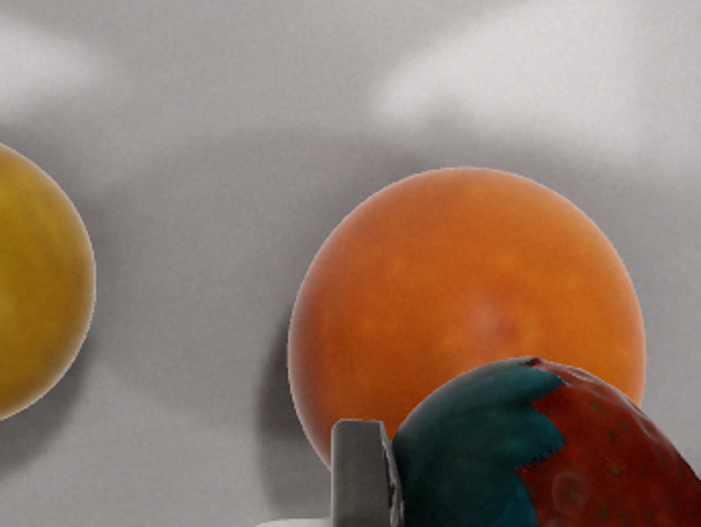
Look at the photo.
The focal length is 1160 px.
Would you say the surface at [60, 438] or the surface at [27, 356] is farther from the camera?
The farther one is the surface at [60, 438].

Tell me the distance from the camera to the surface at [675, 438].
I'd say 278 millimetres.

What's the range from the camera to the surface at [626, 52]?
Estimated at 252 millimetres.

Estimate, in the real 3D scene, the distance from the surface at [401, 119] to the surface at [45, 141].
Roughly 78 millimetres.

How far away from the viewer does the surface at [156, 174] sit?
About 255 millimetres from the camera.

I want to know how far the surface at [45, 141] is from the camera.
Estimated at 252 millimetres.

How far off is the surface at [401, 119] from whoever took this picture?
Around 254 millimetres.

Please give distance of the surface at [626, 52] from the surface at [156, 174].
Roughly 104 millimetres.

